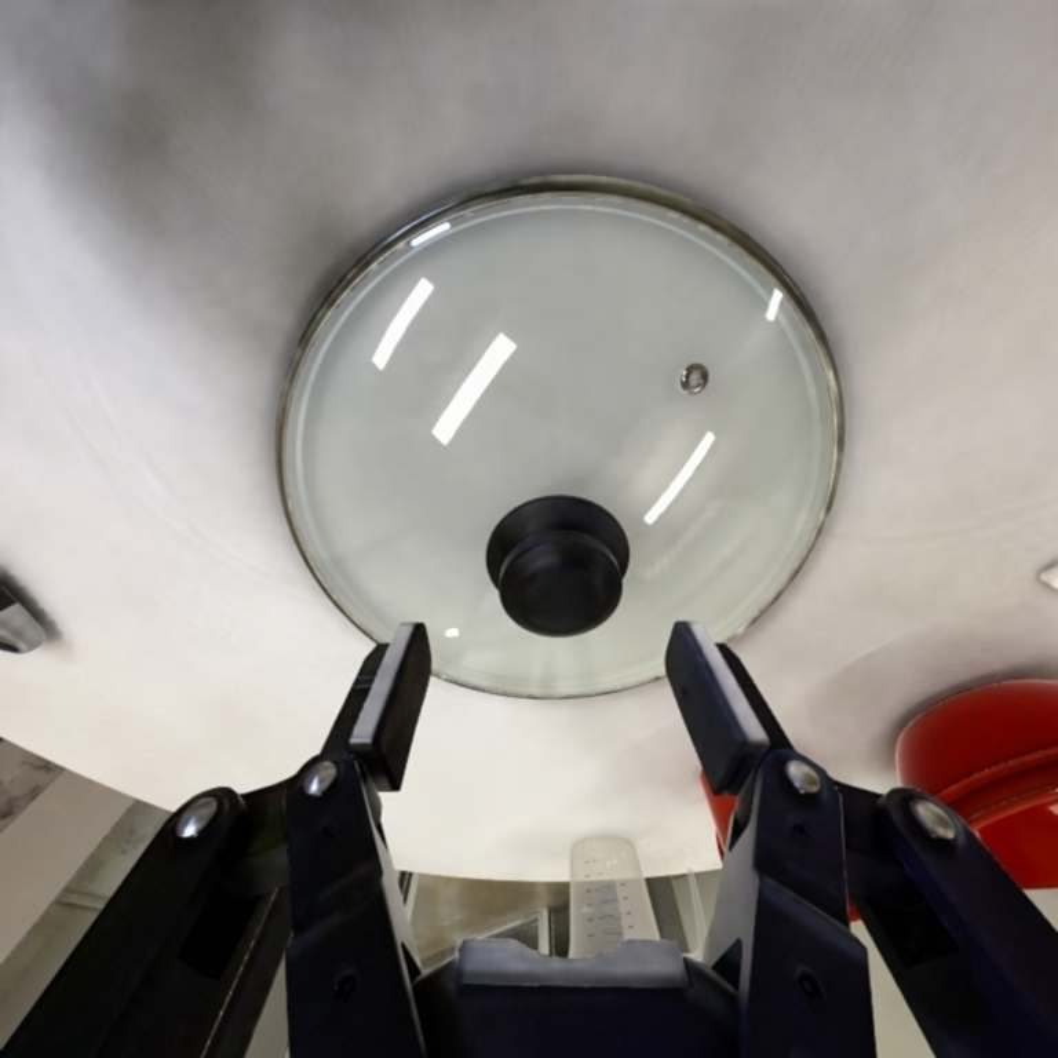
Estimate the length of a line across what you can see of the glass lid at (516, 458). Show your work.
Real span ~ 23.0 cm
Edges: (310, 571), (808, 300)
Apparent span = sqrt((808 - 310)**2 + (571 - 300)**2) = 567 px
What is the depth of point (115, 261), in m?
0.130
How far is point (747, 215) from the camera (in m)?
0.123
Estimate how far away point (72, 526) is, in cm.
18.6
